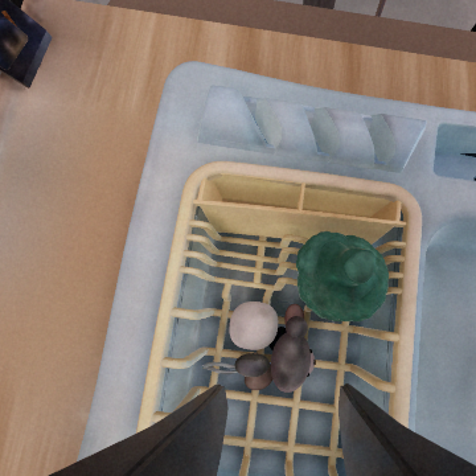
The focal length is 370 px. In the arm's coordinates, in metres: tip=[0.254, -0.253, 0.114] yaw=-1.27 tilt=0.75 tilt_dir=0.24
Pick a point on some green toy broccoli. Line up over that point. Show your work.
Green toy broccoli: at (355, 295)
Spot straight below the gripper: (278, 350)
Error right in the picture ~ 0.036 m
Error up in the picture ~ 0.032 m
Picture right, in the arm's axes = (cos(yaw), sin(yaw)) = (cos(-1.27), sin(-1.27)) = (0.296, -0.955)
Picture up, in the arm's axes = (-sin(yaw), cos(yaw)) = (0.955, 0.296)
Move = error right * picture right + error up * picture up = 0.036 * (0.296, -0.955) + 0.032 * (0.955, 0.296) = (0.041, -0.025) m
Goal = tip + move = (0.254, -0.253) + (0.041, -0.025) = (0.295, -0.278) m
Length of the move = sqrt(0.041**2 + (-0.025)**2) = 0.048 m
Lined up to begin with (within 0.02 m)? 0.048 >= 0.02, so no
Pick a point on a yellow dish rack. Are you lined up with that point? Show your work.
Yellow dish rack: at (295, 220)
Spot straight below the gripper: (278, 350)
Error right in the picture ~ 0.008 m
Error up in the picture ~ 0.074 m
Picture right, in the arm's axes = (cos(yaw), sin(yaw)) = (cos(-1.27), sin(-1.27)) = (0.296, -0.955)
Picture up, in the arm's axes = (-sin(yaw), cos(yaw)) = (0.955, 0.296)
Move = error right * picture right + error up * picture up = 0.008 * (0.296, -0.955) + 0.074 * (0.955, 0.296) = (0.073, 0.014) m
Goal = tip + move = (0.254, -0.253) + (0.073, 0.014) = (0.327, -0.239) m
Length of the move = sqrt(0.073**2 + 0.014**2) = 0.074 m
Lined up (within 0.02 m)? 0.074 >= 0.02, so no
